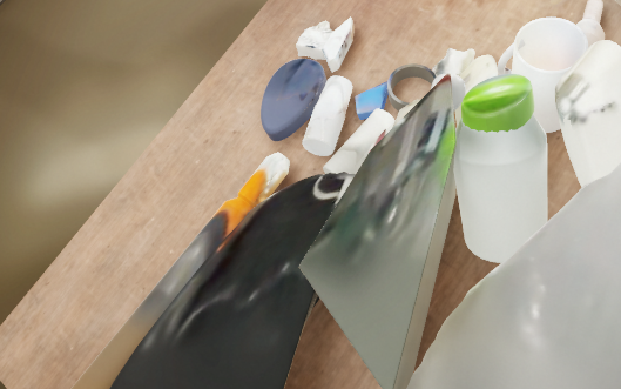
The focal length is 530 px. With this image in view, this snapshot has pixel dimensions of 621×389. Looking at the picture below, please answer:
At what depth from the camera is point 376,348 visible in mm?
519

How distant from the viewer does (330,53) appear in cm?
82.6

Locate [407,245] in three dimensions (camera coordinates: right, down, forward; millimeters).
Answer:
(102, 52, 553)

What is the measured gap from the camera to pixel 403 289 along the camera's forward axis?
533mm

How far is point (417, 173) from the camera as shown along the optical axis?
0.587 metres

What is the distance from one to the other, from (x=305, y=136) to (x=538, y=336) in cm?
42.2

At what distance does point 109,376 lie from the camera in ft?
2.267

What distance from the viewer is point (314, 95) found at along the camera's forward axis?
0.808 m

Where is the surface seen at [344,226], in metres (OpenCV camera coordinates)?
(0.039, 0.035, 0.601)

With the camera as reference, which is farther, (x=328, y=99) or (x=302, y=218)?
(x=328, y=99)

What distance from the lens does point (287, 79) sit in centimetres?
83.6

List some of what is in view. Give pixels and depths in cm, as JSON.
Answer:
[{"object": "white irregular block", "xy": [325, 46], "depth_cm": 83.5}, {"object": "translucent container", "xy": [504, 190], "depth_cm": 57.4}]

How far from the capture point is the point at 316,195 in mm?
700

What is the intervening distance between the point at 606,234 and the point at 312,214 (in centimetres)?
33.2

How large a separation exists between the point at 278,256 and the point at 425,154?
0.220 metres

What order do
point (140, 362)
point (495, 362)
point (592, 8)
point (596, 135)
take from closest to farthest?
1. point (495, 362)
2. point (596, 135)
3. point (140, 362)
4. point (592, 8)

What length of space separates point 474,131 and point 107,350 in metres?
0.539
